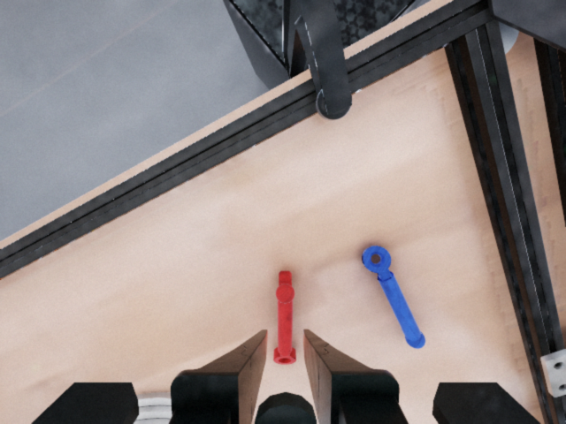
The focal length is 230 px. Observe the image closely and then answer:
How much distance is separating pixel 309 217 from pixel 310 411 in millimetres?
130

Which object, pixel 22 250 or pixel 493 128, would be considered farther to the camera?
pixel 22 250

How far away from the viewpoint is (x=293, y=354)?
0.22 metres

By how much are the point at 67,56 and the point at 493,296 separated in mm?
1388

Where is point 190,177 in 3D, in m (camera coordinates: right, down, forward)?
(-0.066, -0.025, 0.165)

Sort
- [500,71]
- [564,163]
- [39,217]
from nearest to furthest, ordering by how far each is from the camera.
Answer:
[500,71] → [564,163] → [39,217]

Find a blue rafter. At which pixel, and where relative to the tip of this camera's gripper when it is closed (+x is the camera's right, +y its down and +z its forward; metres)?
(417, 339), offset (0.113, 0.020, 0.029)

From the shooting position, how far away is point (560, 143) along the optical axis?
0.17 m

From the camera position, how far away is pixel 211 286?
215 mm

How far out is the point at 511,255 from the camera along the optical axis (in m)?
0.19

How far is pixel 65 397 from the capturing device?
0.09 metres

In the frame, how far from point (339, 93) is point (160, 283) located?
212 mm

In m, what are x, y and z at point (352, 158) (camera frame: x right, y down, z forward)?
(0.054, -0.041, 0.181)

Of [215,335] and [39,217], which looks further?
[39,217]

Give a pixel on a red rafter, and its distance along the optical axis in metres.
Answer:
[284, 291], 0.186 metres

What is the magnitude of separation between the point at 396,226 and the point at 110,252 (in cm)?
24.8

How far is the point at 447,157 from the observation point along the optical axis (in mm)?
180

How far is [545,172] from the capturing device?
18.3 centimetres

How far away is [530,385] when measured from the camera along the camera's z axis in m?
0.25
